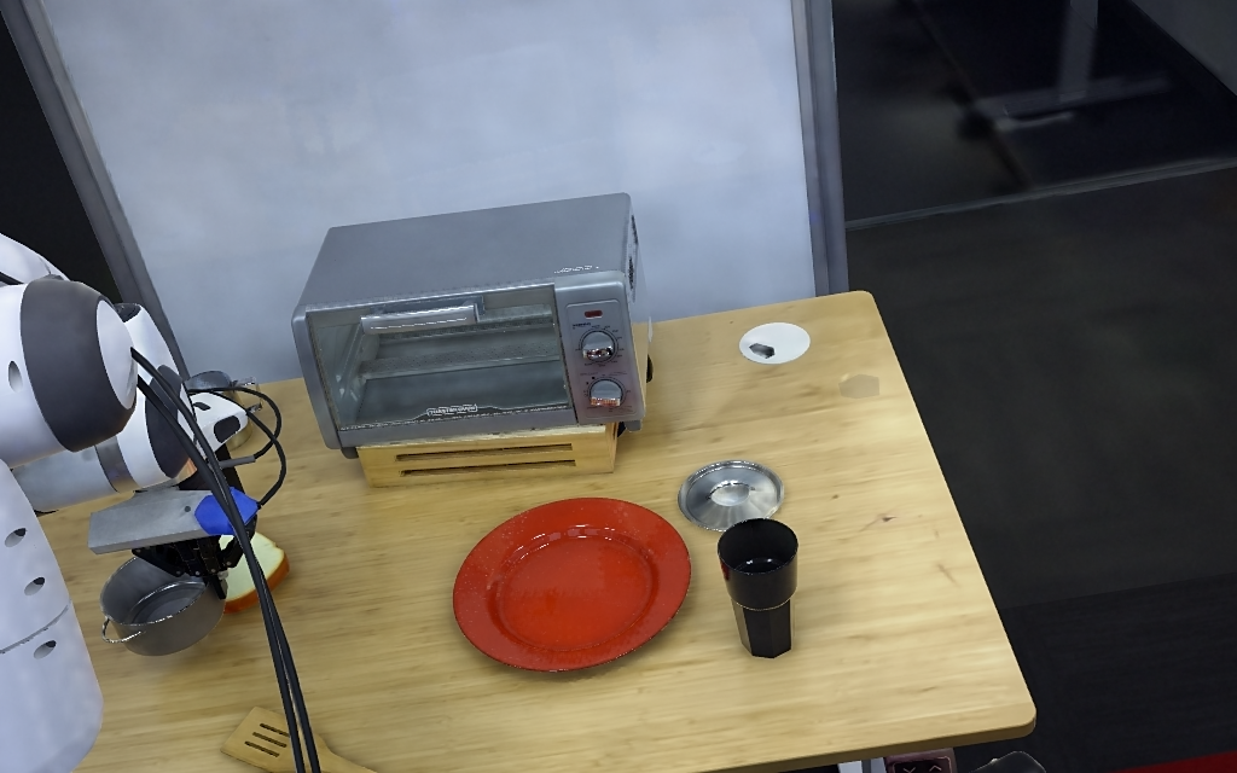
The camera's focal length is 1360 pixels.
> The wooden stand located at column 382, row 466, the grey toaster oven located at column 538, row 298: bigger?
The grey toaster oven.
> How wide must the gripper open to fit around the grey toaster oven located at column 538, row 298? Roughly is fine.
Around 0.3 metres.
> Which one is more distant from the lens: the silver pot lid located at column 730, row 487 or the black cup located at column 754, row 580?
The silver pot lid.
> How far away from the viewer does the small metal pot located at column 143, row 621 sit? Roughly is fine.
Around 1.5 metres.
